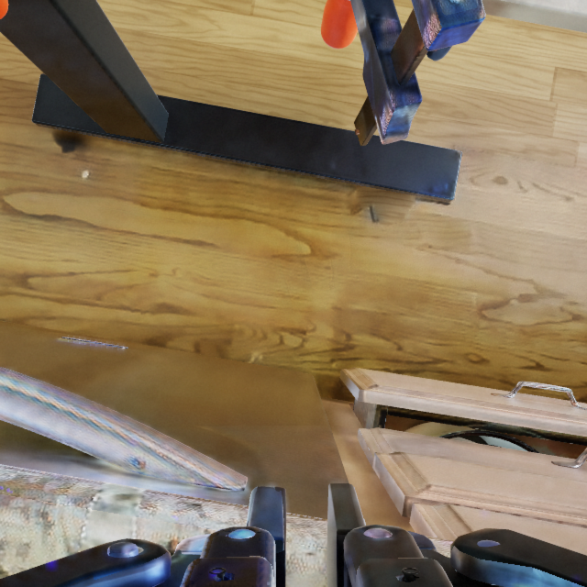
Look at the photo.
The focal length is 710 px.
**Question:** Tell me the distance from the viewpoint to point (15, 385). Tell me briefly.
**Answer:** Estimated at 33.3 centimetres.

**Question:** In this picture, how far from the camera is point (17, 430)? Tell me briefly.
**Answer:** Around 37.3 centimetres.

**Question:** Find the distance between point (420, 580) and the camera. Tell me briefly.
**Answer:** Approximately 9.2 centimetres.

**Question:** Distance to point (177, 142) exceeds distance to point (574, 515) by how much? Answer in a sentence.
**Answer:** Point (177, 142) is 64.3 centimetres farther back.

